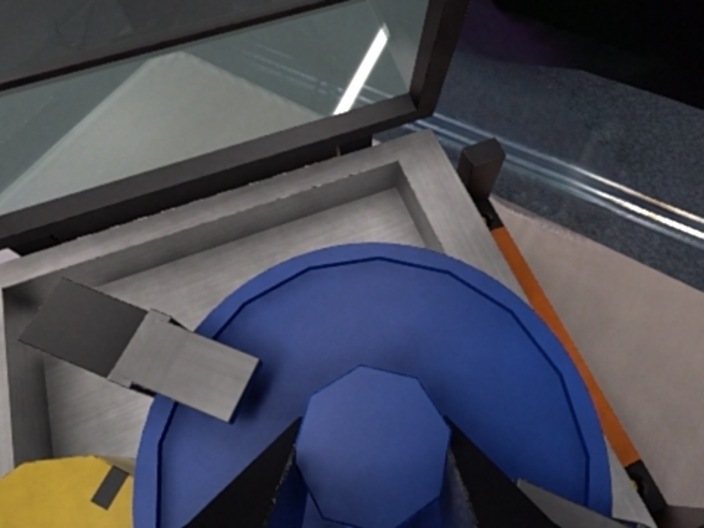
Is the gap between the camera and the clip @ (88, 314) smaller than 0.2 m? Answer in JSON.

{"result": true}

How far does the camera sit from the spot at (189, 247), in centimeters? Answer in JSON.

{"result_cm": 21.6}

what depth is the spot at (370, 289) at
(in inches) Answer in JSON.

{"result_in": 3.2}

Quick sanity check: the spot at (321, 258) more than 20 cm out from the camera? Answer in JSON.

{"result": false}

